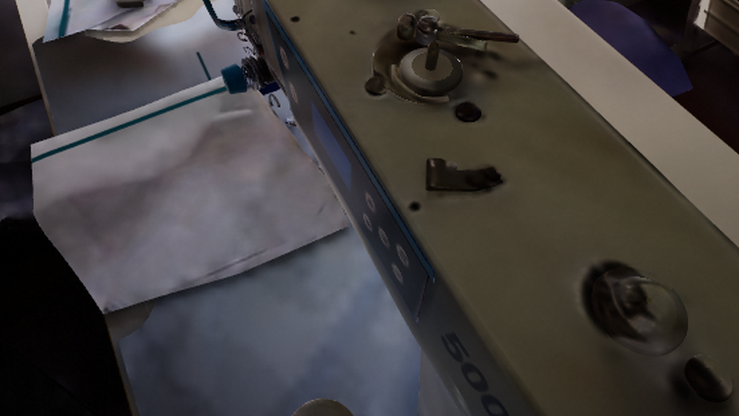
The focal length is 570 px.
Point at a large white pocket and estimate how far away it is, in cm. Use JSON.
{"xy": [239, 201], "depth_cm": 47.1}
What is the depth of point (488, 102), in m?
0.24
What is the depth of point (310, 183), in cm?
48.3
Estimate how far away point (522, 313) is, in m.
0.19
